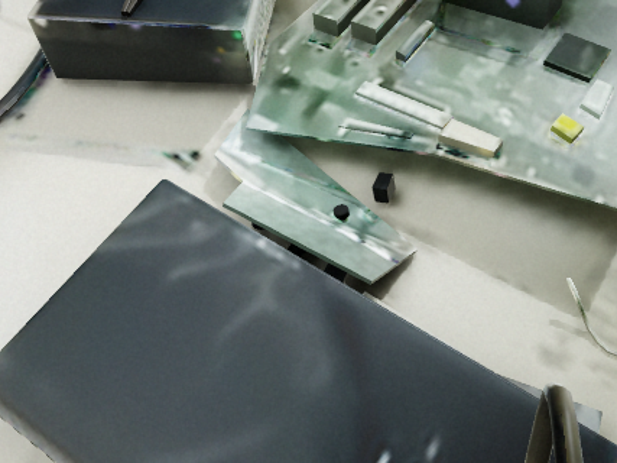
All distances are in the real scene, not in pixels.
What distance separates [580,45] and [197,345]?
7.73 inches

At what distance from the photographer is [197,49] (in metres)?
0.274

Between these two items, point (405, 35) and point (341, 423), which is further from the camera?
point (405, 35)

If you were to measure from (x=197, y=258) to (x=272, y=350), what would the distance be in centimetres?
4.0

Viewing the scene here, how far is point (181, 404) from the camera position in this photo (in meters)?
0.182

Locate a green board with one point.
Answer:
[296, 211]

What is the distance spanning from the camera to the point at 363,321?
0.198 m

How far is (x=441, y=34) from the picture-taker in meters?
0.286

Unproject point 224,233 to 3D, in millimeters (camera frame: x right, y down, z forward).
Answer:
(-27, 1, 214)

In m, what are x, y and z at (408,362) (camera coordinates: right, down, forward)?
(0.029, 0.038, 0.192)

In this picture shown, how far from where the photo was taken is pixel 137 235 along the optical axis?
0.697 ft

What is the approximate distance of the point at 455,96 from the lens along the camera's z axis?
26.5cm

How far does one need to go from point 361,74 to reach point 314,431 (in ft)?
0.515

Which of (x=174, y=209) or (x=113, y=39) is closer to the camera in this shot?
(x=174, y=209)

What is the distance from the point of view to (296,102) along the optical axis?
27.2 centimetres

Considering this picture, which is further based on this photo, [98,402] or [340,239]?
[340,239]

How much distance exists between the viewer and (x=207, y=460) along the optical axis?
0.173 meters

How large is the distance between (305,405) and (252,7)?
0.558 ft
